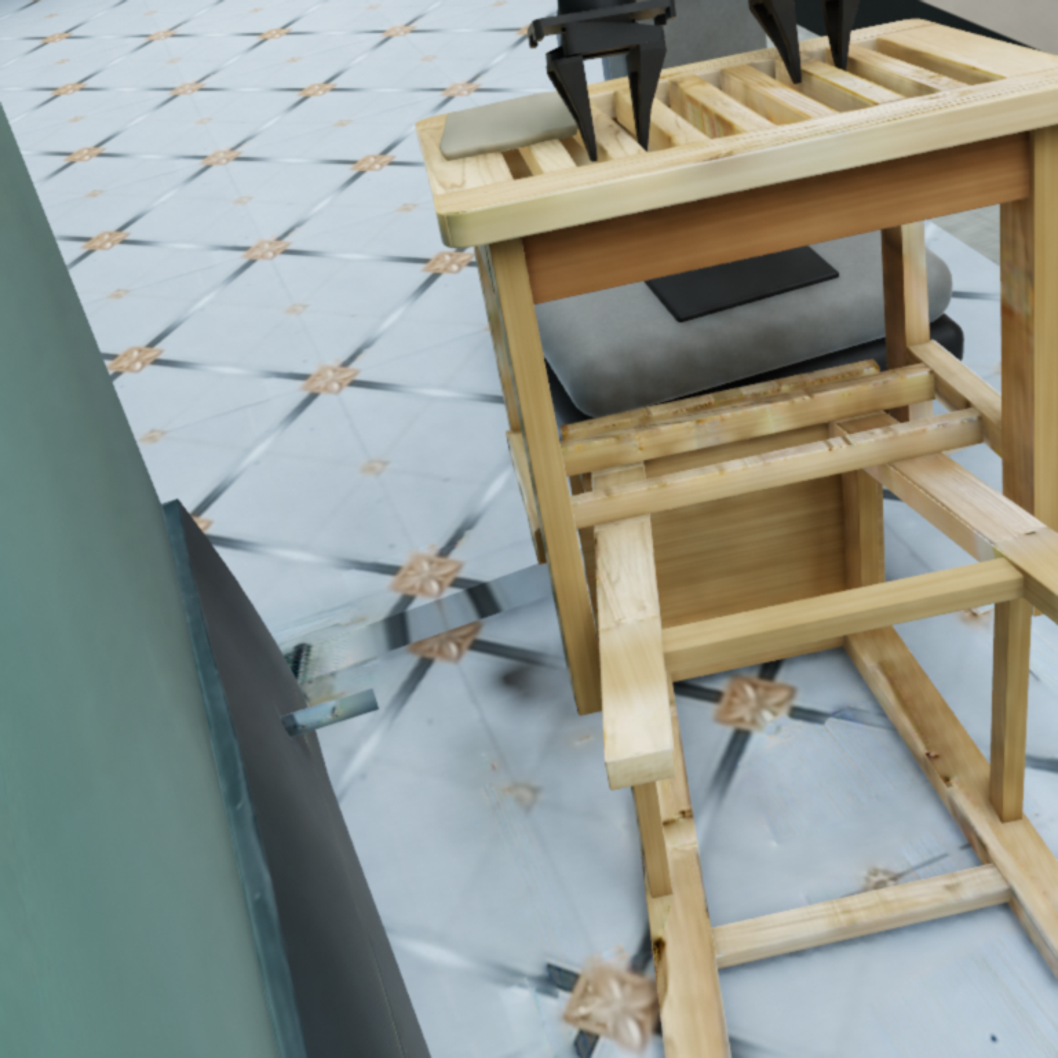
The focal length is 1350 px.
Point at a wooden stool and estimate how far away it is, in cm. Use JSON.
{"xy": [750, 131], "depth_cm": 94.8}
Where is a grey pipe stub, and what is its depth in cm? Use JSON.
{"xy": [318, 717], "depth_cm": 124.4}
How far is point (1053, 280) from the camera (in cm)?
99.2
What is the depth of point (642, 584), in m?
1.04
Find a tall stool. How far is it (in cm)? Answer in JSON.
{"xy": [683, 590], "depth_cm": 140.5}
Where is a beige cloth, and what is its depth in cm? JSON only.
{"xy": [509, 124], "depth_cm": 107.5}
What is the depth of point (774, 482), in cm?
114.8
